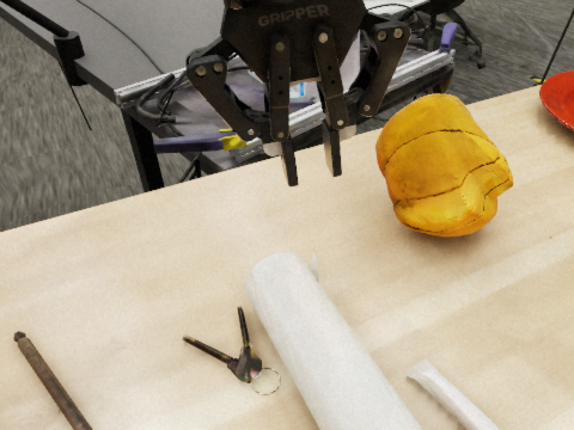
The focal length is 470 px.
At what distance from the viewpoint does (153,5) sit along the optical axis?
3.935ft

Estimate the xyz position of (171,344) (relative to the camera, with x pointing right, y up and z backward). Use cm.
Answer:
(-9.2, -10.4, -38.1)

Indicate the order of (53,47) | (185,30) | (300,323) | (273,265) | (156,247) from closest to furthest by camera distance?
(300,323) → (273,265) → (156,247) → (53,47) → (185,30)

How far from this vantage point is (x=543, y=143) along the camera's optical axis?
23.98 inches

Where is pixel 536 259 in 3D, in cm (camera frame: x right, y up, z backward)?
(24.1, -4.3, -45.0)

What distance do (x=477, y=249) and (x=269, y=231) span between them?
8.18 inches

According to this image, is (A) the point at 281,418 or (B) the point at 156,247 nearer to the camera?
(A) the point at 281,418

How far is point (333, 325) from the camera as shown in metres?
0.331

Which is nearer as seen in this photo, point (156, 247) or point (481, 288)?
point (481, 288)

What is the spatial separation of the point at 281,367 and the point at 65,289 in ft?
0.682

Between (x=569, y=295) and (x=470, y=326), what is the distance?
0.344 ft

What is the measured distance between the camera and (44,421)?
1.100ft

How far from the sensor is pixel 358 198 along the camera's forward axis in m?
0.522

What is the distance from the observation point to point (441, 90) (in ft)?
3.247

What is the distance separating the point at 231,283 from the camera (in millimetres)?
430

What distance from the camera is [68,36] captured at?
927 mm

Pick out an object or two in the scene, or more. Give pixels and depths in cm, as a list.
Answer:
- white paper roll (312, 338): 32.2 cm
- long white rod (444, 395): 33.3 cm
- plush pumpkin (426, 189): 40.7 cm

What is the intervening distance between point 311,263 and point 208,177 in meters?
0.203
